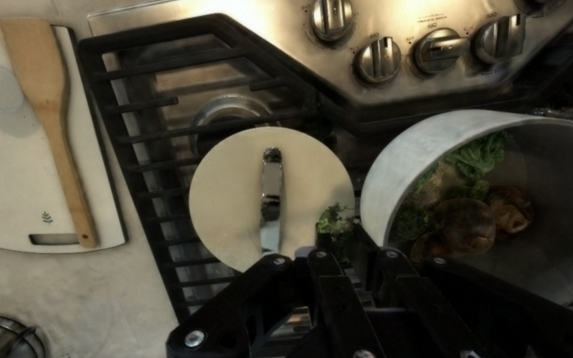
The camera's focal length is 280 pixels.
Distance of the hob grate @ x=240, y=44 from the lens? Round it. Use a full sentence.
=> The hob grate @ x=240, y=44 sits 28 centimeters from the camera.
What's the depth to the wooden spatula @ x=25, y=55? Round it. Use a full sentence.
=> Relative to the camera, the wooden spatula @ x=25, y=55 sits at a depth of 31 centimeters.
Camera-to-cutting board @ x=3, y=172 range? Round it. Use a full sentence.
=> The z-distance from the camera to the cutting board @ x=3, y=172 is 37 centimeters.
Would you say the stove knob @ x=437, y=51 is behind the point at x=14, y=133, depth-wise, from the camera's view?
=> no
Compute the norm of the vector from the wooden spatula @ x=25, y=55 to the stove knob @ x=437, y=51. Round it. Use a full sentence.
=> The vector from the wooden spatula @ x=25, y=55 to the stove knob @ x=437, y=51 has a length of 45 centimeters.
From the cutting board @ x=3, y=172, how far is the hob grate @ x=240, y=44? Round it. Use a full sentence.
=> The straight-line distance between the cutting board @ x=3, y=172 and the hob grate @ x=240, y=44 is 37 centimeters.
